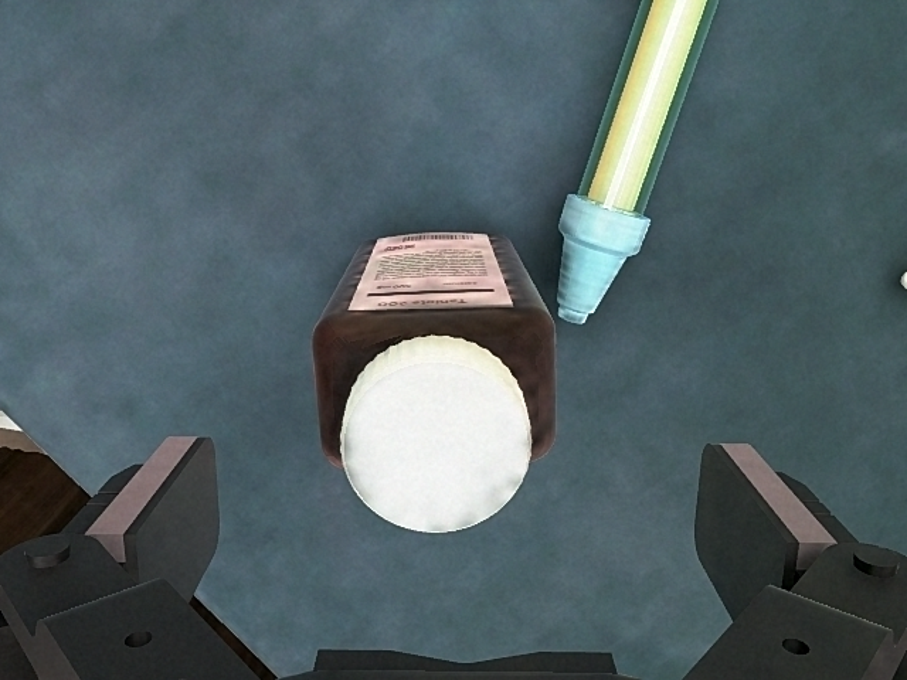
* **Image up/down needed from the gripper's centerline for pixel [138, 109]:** Up
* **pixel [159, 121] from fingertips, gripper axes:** 10.8 cm to the left / 6.0 cm up / 17.6 cm forward
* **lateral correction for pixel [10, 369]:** Left
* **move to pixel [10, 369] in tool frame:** 17.7 cm to the left / 3.5 cm down / 17.7 cm forward
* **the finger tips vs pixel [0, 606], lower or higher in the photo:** Higher
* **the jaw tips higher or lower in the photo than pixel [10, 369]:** Lower
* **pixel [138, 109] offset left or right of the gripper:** 11.6 cm to the left
